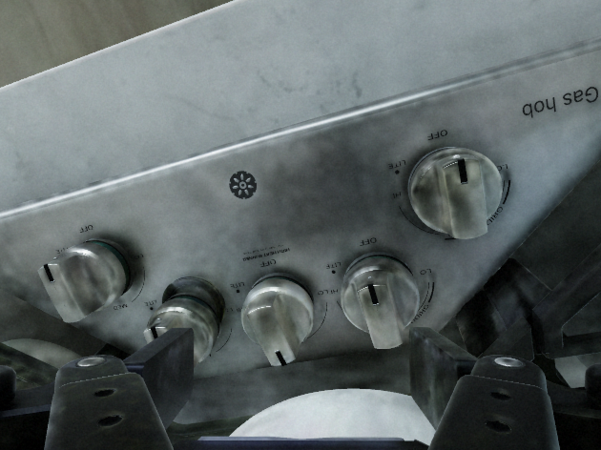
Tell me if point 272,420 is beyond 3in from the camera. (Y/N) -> Y.
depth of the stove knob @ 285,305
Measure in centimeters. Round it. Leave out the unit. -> 21
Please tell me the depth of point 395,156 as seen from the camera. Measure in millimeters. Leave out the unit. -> 204
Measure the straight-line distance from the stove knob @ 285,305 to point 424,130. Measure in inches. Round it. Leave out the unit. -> 5
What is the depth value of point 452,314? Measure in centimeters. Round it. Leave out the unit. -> 22
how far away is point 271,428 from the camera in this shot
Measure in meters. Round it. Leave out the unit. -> 0.18
